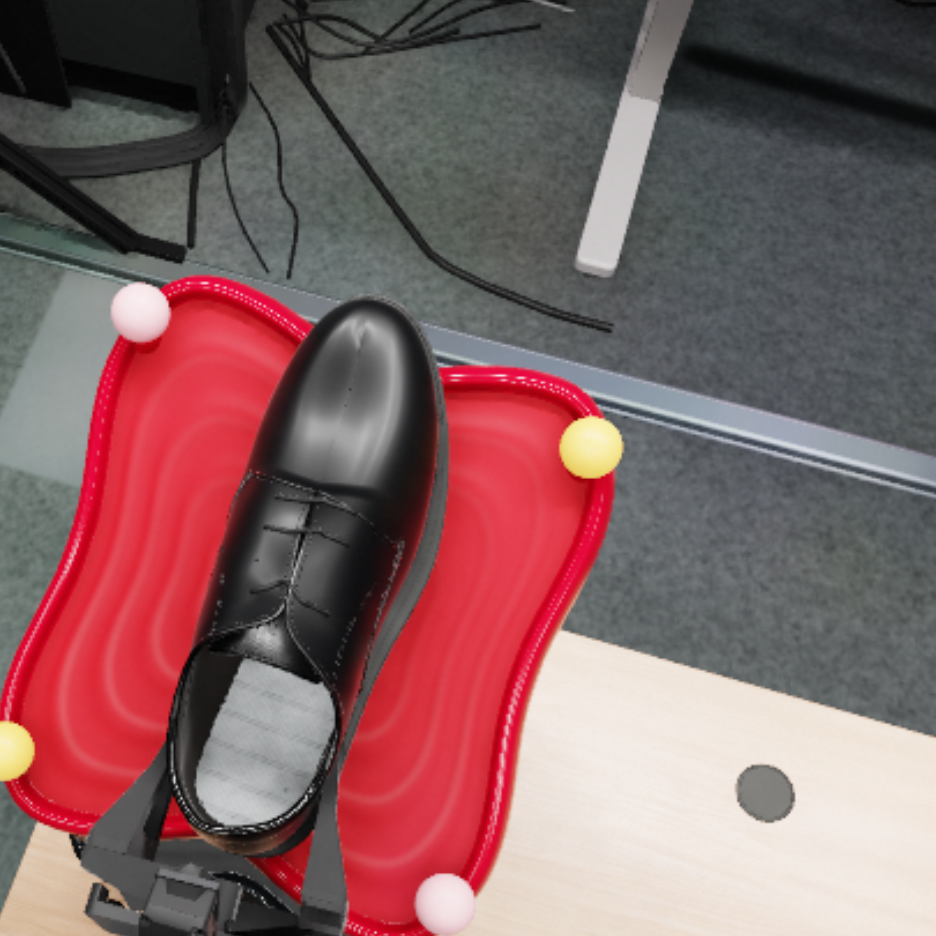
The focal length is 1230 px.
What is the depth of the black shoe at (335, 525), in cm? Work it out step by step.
Physical span ≈ 27.1 cm
Edges: (219, 848), (412, 314)
Span in the image = √((412 - 219)² + (848 - 314)²) = 568 px
Distance from the camera = focal length × physical span / span in the image = 1230 × 27.1 / 568 = 58.7 cm
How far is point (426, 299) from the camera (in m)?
1.978
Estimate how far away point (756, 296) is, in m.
1.980
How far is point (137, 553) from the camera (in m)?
0.676
